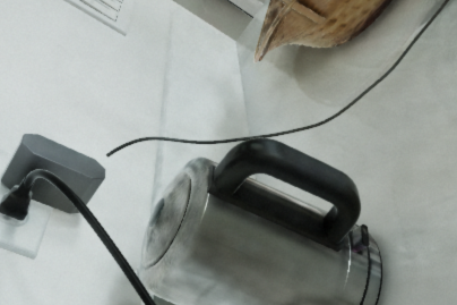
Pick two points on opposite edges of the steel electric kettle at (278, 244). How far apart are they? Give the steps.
Actual size ≈ 19.3 cm
Endpoints: (161, 194), (368, 283)
Size in pixels = √((368 − 161)² + (283 − 194)²) = 225 px
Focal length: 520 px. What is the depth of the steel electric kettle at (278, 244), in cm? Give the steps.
Distance from the camera = focal length × actual size / size in pixels = 520 × 19.3 / 225 = 44.6 cm
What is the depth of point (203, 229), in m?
0.387
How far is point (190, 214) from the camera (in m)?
0.395
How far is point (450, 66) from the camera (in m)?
0.513
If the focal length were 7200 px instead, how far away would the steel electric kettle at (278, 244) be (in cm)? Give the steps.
Distance from the camera = focal length × actual size / size in pixels = 7200 × 19.3 / 225 = 617.6 cm
